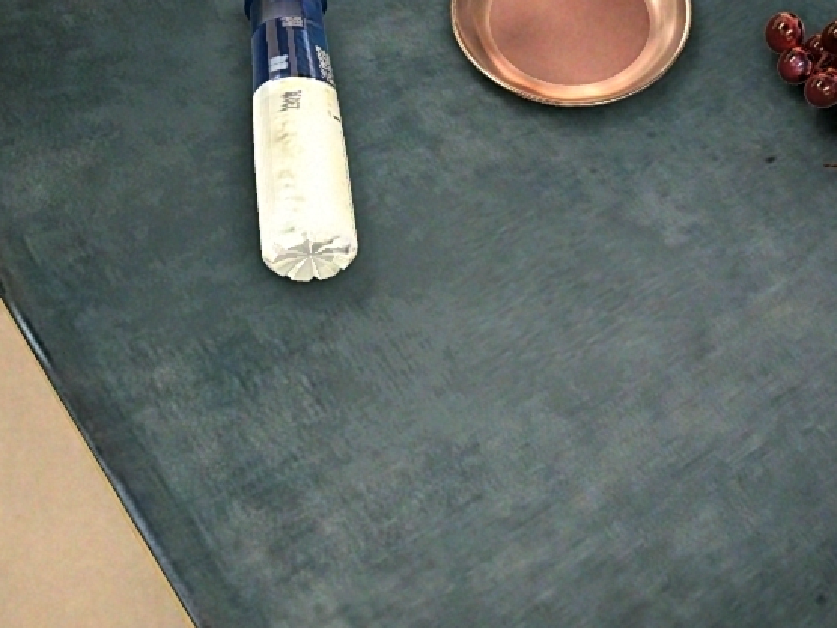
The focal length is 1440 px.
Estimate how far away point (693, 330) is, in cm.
74.9
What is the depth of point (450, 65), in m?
0.828
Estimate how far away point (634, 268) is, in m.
0.766
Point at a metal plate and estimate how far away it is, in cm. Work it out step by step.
Position in the image: (602, 32)
Edge pixels: (450, 12), (692, 12)
Size in pixels = 692 − 450 = 242 px
True size ≈ 13.9 cm
Distance from the camera = focal length × true size / size in pixels = 1440 × 13.9 / 242 = 82.7 cm
